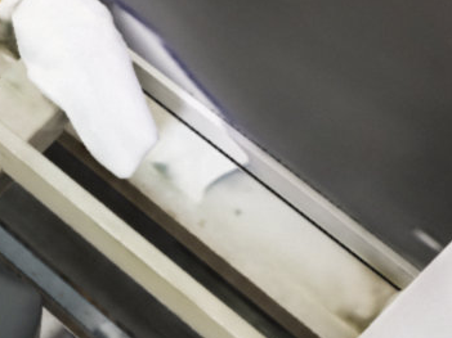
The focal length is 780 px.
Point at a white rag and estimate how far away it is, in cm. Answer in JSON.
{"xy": [66, 25], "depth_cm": 41.7}
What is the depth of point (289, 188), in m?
0.45
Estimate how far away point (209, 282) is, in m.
0.71
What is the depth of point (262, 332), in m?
0.71
